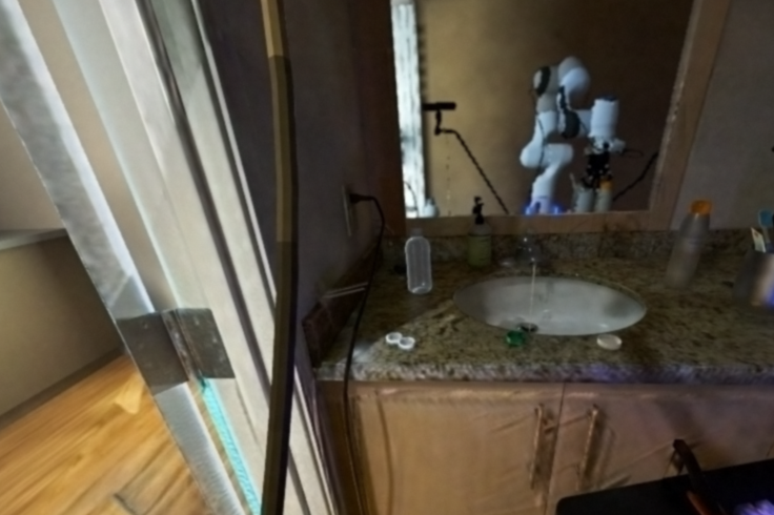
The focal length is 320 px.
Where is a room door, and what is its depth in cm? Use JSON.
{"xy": [54, 137], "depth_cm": 34.8}
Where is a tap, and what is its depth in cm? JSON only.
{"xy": [525, 253], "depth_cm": 89.0}
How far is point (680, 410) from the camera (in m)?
0.57
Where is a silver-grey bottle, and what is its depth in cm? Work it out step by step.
Position in the image: (681, 258)
Edge pixels: (674, 287), (698, 214)
Span in the image = √((698 - 674)² + (287 - 214)²) = 77 px
Physical span ≈ 17.0 cm
Distance from the camera = focal length · physical span / span in the image = 320 · 17.0 / 77 = 70.6 cm
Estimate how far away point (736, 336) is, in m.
0.57
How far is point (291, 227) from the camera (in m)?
0.07
